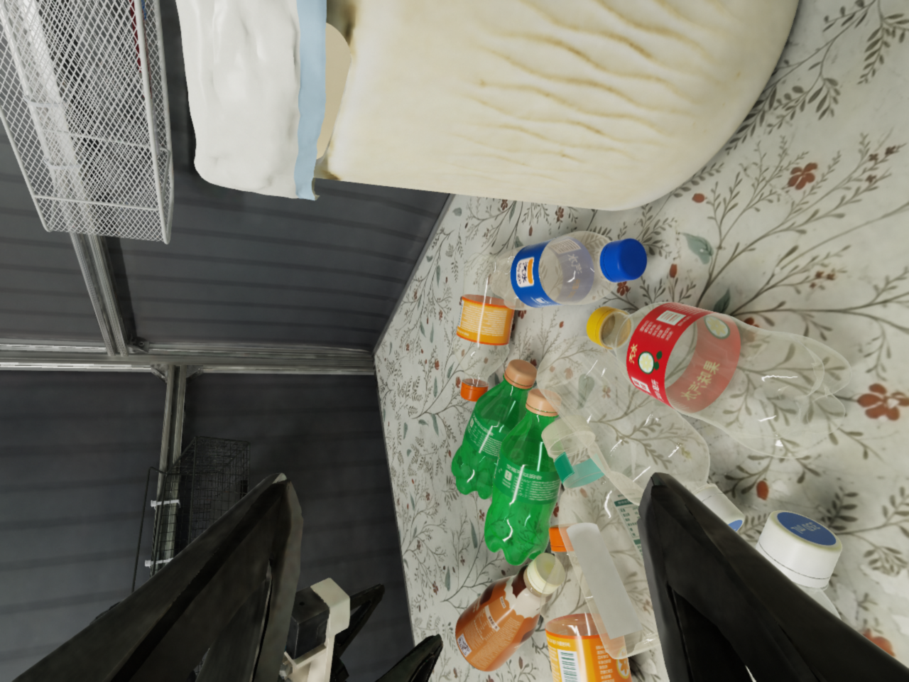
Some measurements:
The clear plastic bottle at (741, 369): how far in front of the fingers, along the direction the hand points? In the gripper's forward direction, the gap from the tips to the clear plastic bottle at (741, 369) measures 120 mm.
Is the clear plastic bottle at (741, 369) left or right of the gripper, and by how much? The TCP must translate sideways to align with the clear plastic bottle at (741, 369), by 133 mm to the right.
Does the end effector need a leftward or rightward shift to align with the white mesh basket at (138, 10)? To bring the tool in line with the white mesh basket at (138, 10), nudge it left.
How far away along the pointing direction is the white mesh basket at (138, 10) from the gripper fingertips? The white mesh basket at (138, 10) lies ahead of the gripper tips, along the gripper axis, by 340 mm.
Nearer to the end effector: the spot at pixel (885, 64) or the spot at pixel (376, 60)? Of the spot at pixel (376, 60) and the spot at pixel (885, 64), the fingers are closer to the spot at pixel (376, 60).
